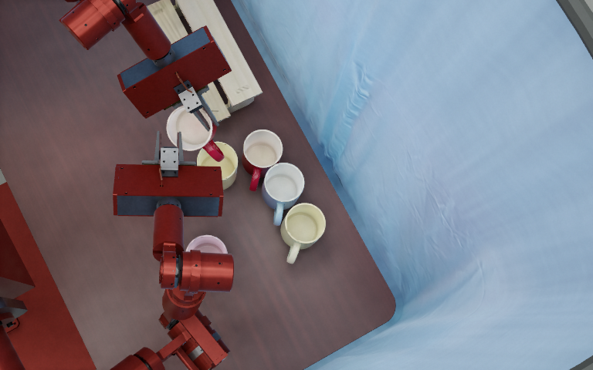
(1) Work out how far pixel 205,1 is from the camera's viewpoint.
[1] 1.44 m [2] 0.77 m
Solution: 1
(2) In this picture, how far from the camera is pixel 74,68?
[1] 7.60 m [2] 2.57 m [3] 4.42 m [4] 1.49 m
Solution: 4
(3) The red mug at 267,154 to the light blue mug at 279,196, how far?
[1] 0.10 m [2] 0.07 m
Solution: 1
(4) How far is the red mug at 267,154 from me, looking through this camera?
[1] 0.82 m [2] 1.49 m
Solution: 2
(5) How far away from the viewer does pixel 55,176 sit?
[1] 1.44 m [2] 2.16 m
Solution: 1
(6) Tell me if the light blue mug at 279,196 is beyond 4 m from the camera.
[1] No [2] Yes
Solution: 1
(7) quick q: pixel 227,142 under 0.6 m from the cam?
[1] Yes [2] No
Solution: 2
